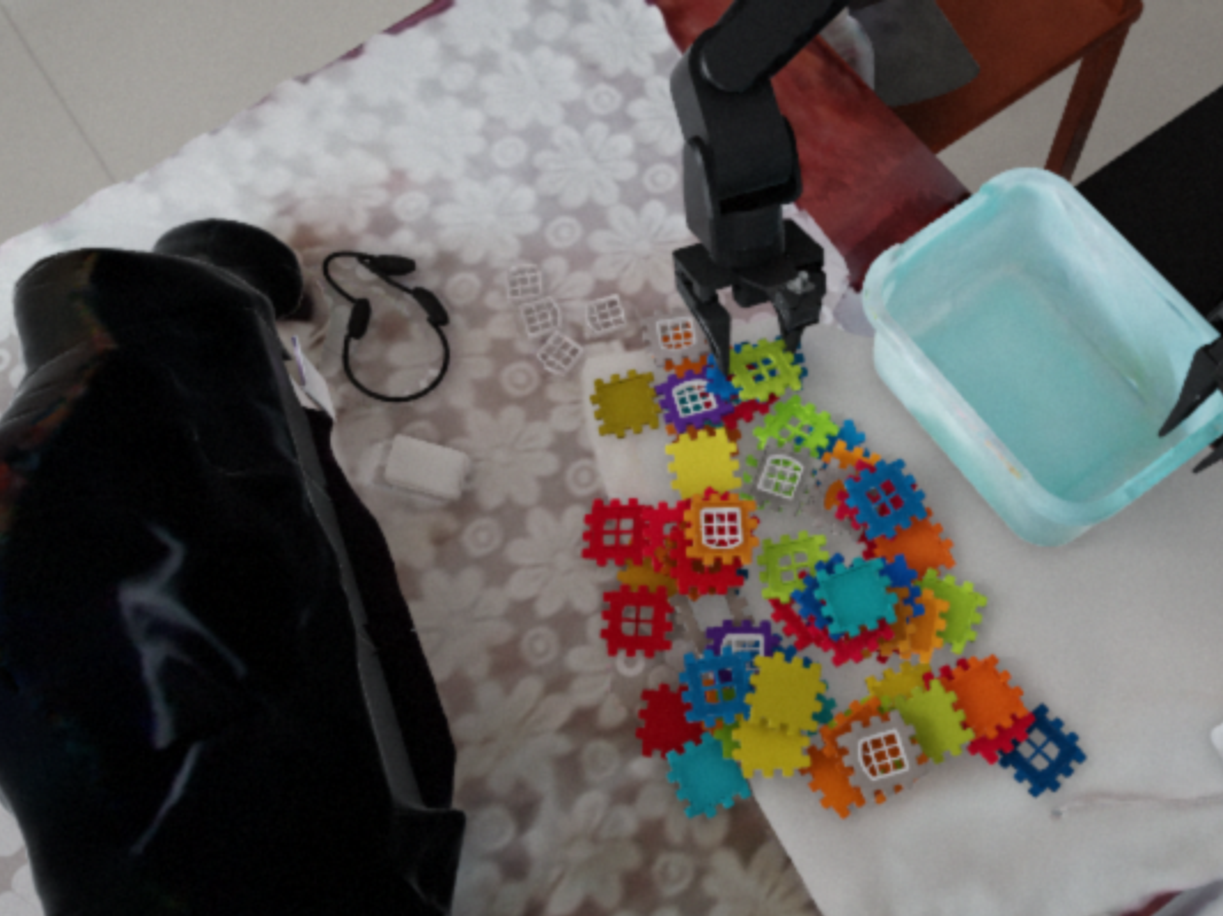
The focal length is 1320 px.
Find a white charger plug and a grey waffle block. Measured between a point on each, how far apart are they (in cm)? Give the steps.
White charger plug: pixel (409, 453), depth ~ 107.1 cm
Grey waffle block: pixel (861, 774), depth ~ 94.1 cm
Difference across the image ~ 41.6 cm
Depth difference = 107.1 - 94.1 = 13.0 cm
Total distance = sqrt(difference across the image**2 + depth difference**2) = sqrt(41.6**2 + 13.0**2) = 43.6 cm
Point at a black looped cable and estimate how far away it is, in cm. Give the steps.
Pixel: (375, 265)
Edge pixels: (348, 332), (446, 310)
Apparent size = sqrt((446 - 348)**2 + (332 - 310)**2) = 100 px
Real size ~ 8.4 cm
Depth = focal length * real size / apparent size = 1320 * 8.4 / 100 = 110.9 cm
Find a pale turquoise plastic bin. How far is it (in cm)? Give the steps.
Pixel: (1056, 402)
Edge pixels: (934, 222), (1157, 481)
Apparent size = sqrt((1157 - 934)**2 + (481 - 222)**2) = 342 px
Real size ~ 25.1 cm
Depth = focal length * real size / apparent size = 1320 * 25.1 / 342 = 96.9 cm
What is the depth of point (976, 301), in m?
1.101
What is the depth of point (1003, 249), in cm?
109.1
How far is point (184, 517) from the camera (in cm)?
84.2
